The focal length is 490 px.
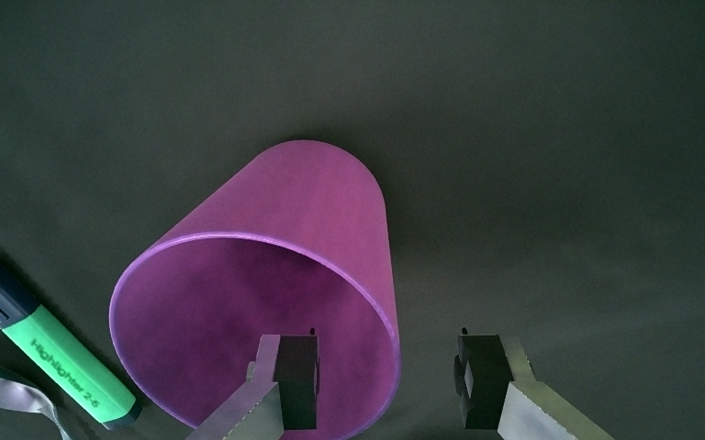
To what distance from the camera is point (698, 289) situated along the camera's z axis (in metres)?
0.197

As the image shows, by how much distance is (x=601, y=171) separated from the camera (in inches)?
6.97

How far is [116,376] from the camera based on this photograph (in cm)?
26.8

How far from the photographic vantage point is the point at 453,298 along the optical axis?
21.4cm

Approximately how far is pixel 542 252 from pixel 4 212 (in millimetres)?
234

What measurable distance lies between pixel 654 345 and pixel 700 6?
139mm

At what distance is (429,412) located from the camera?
0.253m

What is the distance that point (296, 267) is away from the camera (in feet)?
0.672

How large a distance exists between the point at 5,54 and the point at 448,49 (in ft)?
0.530

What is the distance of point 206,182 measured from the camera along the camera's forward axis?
199 millimetres

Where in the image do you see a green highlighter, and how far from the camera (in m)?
[81,386], 0.254 m

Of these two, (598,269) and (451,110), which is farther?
(598,269)

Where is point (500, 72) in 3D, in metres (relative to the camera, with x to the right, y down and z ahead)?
(0.050, -0.049, 0.164)

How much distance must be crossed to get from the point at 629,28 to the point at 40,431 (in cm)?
37.0

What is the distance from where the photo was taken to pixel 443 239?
0.654 ft

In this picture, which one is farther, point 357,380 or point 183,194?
point 183,194

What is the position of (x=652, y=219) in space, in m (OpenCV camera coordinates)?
(0.113, 0.000, 0.184)

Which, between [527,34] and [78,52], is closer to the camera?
[527,34]
